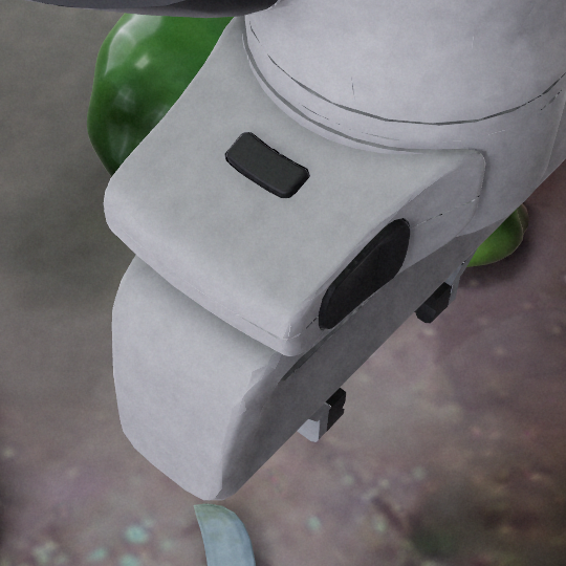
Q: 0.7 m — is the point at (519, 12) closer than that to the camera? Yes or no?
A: Yes.
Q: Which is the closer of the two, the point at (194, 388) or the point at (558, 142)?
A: point at (194, 388)
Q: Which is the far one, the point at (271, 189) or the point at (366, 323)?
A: point at (366, 323)
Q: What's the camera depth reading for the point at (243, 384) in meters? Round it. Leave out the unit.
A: 0.32
